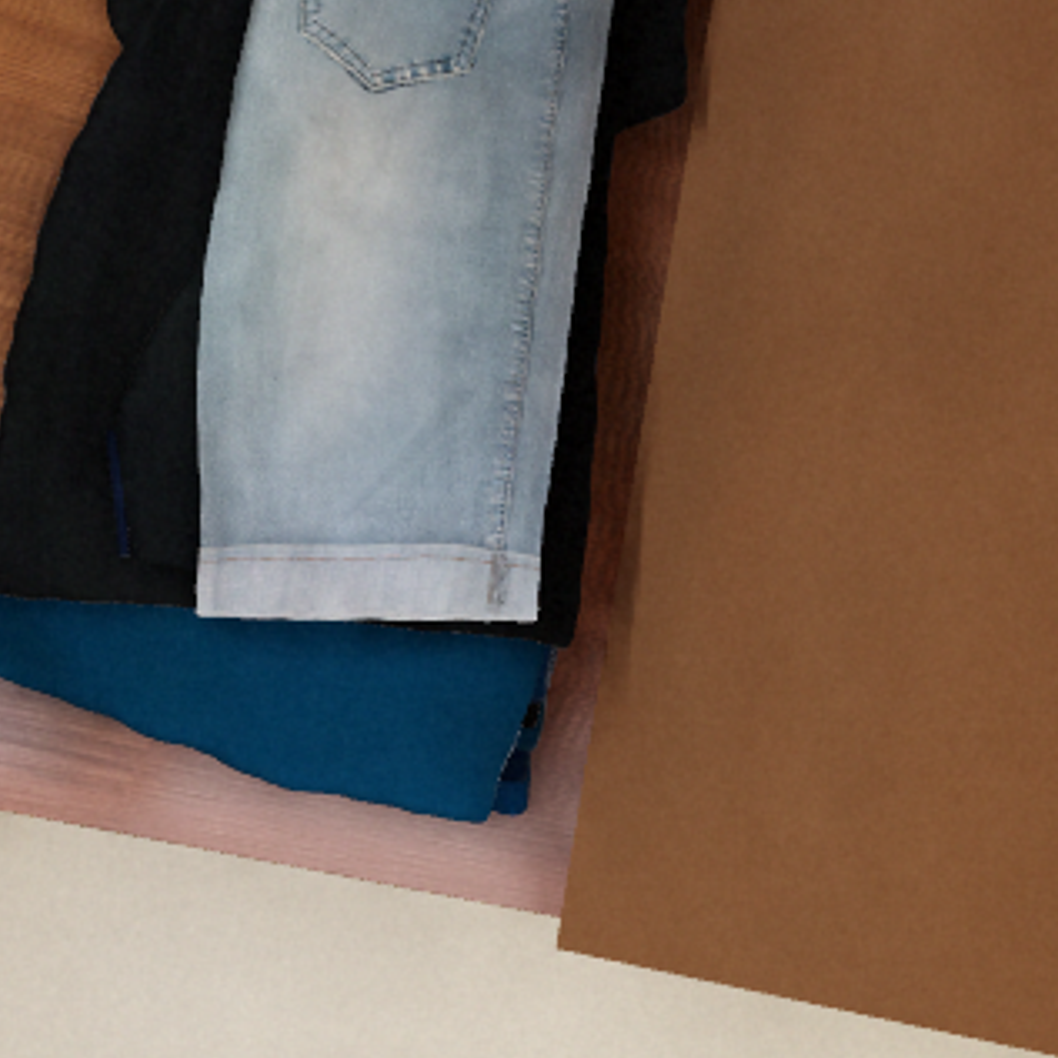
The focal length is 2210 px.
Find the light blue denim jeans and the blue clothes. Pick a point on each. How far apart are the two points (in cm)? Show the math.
Light blue denim jeans: pixel (432, 365), depth ≈ 129.5 cm
Blue clothes: pixel (342, 709), depth ≈ 131.7 cm
Difference in the image plane ≈ 21.0 cm
Depth difference = 131.7 - 129.5 = 2.2 cm
Straight-line distance = √(difference in the image plane² + depth difference²) = √(21.0² + 2.2²) = 21.1 cm
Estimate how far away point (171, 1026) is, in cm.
205.7
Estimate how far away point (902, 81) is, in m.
1.201
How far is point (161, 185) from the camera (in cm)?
133.4
